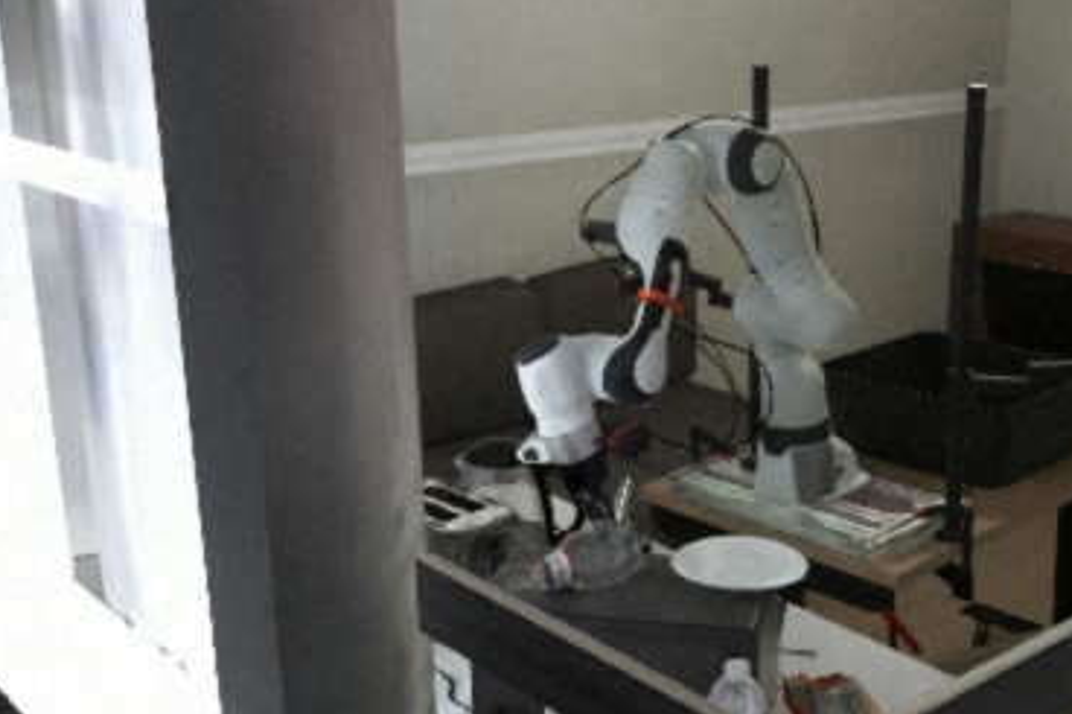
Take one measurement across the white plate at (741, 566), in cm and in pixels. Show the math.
Actual size ≈ 17.0 cm
Opposite edges: (672, 563), (806, 563)
Size in pixels = 806 - 672 = 134 px
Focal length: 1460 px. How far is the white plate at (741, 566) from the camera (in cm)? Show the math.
Depth = focal length · actual size / size in pixels = 1460 · 17.0 / 134 = 185.2 cm
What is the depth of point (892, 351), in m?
3.08
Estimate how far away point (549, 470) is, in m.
2.34
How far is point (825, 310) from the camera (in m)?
2.39
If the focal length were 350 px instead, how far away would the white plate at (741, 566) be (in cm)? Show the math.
Depth = focal length · actual size / size in pixels = 350 · 17.0 / 134 = 44.4 cm
